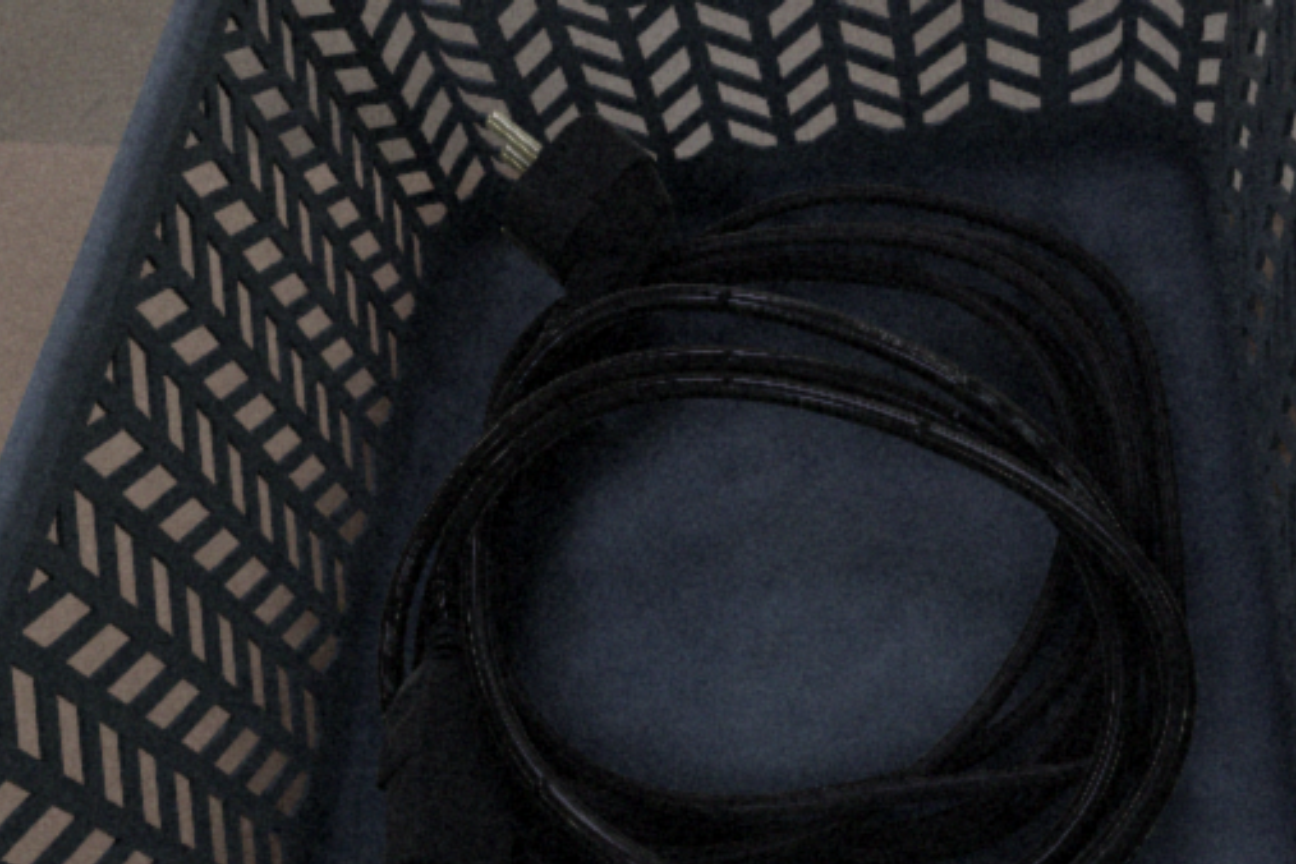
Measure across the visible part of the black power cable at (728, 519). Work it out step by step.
Real size ≈ 14.5 cm
Edge pixels: (422, 512), (1129, 530)
Apparent size = √((1129 − 422)² + (530 − 512)²) = 707 px
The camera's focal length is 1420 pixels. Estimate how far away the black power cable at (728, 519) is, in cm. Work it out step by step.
Distance from the camera = focal length × real size / apparent size = 1420 × 14.5 / 707 = 29.1 cm
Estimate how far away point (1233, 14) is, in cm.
30.0
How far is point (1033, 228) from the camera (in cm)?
33.0
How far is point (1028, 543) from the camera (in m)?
0.313
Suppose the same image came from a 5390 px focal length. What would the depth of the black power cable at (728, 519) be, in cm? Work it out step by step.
Distance from the camera = focal length × real size / apparent size = 5390 × 14.5 / 707 = 110.5 cm
